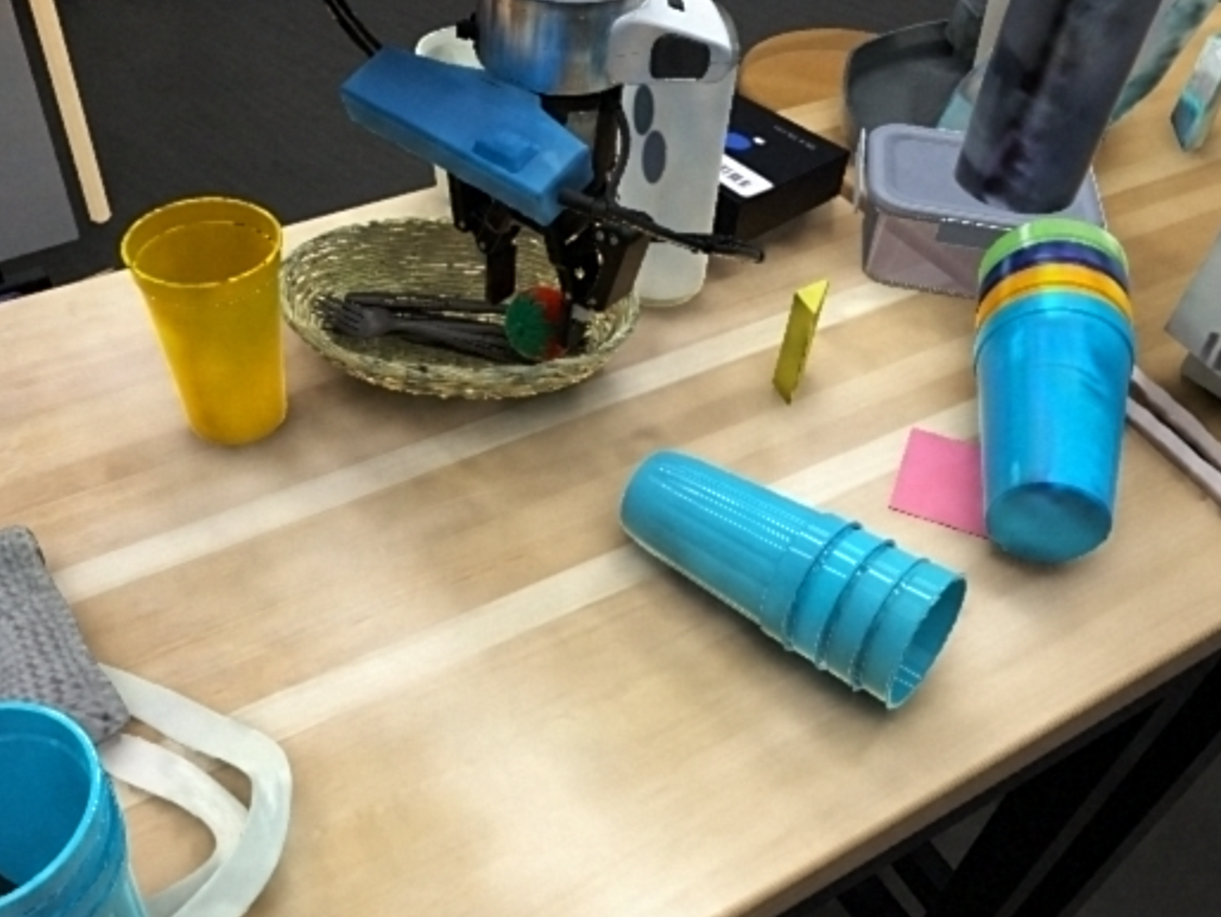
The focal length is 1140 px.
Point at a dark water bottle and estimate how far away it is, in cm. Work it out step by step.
Location: (1065, 98)
Opposite edges: (996, 38), (1128, 83)
Apparent size = √((1128 - 996)² + (83 - 38)²) = 139 px
Actual size ≈ 8.6 cm
Distance = focal length · actual size / apparent size = 1140 · 8.6 / 139 = 70.5 cm
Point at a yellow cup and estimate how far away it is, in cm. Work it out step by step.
Location: (198, 264)
Opposite edges: (201, 199), (205, 438)
Apparent size = √((205 - 201)² + (438 - 199)²) = 239 px
Actual size ≈ 14.0 cm
Distance = focal length · actual size / apparent size = 1140 · 14.0 / 239 = 66.8 cm
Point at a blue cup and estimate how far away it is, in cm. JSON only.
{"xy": [1029, 464], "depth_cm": 61.2}
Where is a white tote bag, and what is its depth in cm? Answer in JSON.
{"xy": [241, 835], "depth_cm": 48.0}
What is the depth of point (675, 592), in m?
0.627
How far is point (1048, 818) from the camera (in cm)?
86.9
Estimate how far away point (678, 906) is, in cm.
50.4
